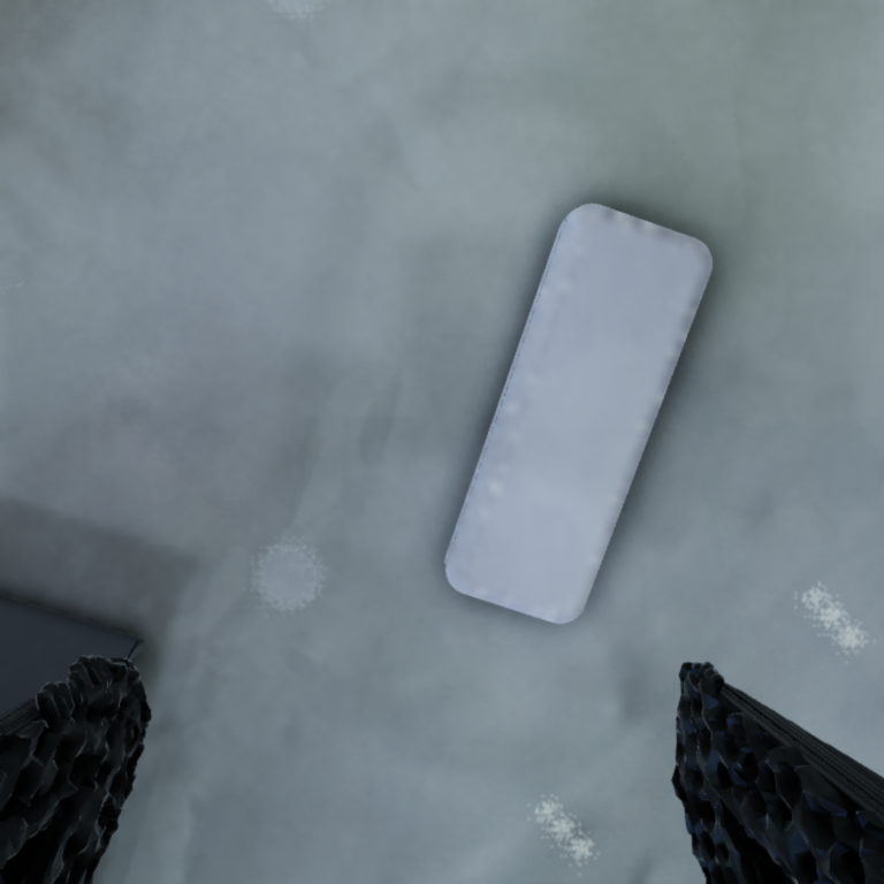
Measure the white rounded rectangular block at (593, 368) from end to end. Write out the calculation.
Physical span ≈ 13.1 cm
Opposite edges: (509, 608), (645, 221)
Span in pixels = √((645 - 509)² + (608 - 221)²) = 410 px
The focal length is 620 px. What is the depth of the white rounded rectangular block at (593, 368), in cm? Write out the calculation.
Distance = focal length · physical span / span in pixels = 620 · 13.1 / 410 = 19.8 cm
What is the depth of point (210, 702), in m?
0.228
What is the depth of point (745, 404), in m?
0.215
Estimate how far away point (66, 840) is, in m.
0.075
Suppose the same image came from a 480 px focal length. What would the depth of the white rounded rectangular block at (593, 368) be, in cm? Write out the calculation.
Distance = focal length · physical span / span in pixels = 480 · 13.1 / 410 = 15.3 cm
